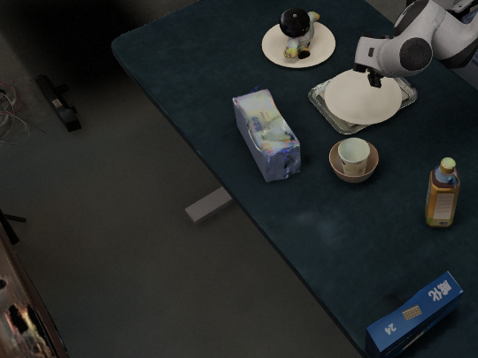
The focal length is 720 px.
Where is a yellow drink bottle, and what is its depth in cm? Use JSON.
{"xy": [441, 214], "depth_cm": 162.8}
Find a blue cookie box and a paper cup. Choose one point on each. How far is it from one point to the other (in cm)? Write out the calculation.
Blue cookie box: pixel (437, 300), depth ≈ 144.8 cm
Paper cup: pixel (360, 152), depth ≈ 177.1 cm
Offset in the image plane ≈ 30.6 cm
Depth offset = 177.1 − 144.8 = 32.3 cm
Straight-line distance = √(offset in the image plane² + depth offset²) = √(30.6² + 32.3²) = 44.5 cm
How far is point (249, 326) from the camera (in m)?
2.303
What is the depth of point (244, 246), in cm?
250.3
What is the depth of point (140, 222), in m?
2.574
